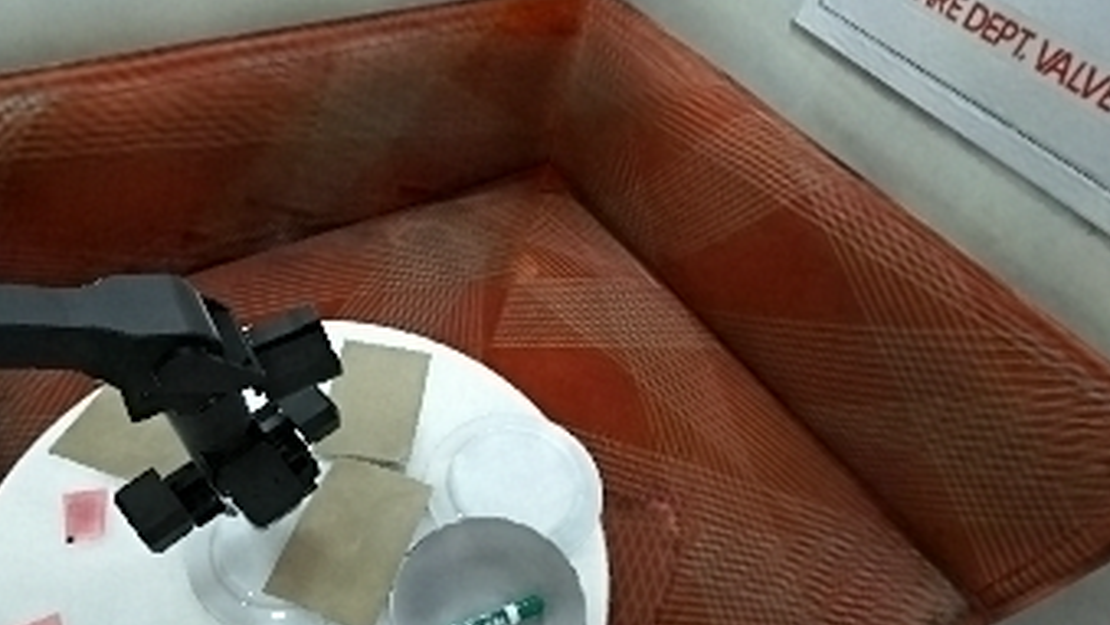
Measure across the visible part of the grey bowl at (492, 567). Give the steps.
Real size ≈ 17.2 cm
Edges: (389, 615), (585, 615)
Size in pixels = 585 − 389 = 196 px
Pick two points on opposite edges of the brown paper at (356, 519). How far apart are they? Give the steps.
Real size ≈ 16.1 cm
Edges: (316, 614), (379, 468)
Size in pixels = √((379 − 316)² + (614 − 468)²) = 159 px
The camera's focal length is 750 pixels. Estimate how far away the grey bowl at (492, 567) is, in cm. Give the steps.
Depth = focal length × real size ÷ size in pixels = 750 × 17.2 ÷ 196 = 65.8 cm
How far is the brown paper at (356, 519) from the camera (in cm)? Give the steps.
Depth = focal length × real size ÷ size in pixels = 750 × 16.1 ÷ 159 = 75.9 cm
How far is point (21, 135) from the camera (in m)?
1.04
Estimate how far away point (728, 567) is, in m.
1.06
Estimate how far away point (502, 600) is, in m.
0.71
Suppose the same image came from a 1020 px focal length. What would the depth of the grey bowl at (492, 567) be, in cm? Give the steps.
Depth = focal length × real size ÷ size in pixels = 1020 × 17.2 ÷ 196 = 89.5 cm
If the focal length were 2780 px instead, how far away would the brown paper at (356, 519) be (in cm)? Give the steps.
Depth = focal length × real size ÷ size in pixels = 2780 × 16.1 ÷ 159 = 281.5 cm
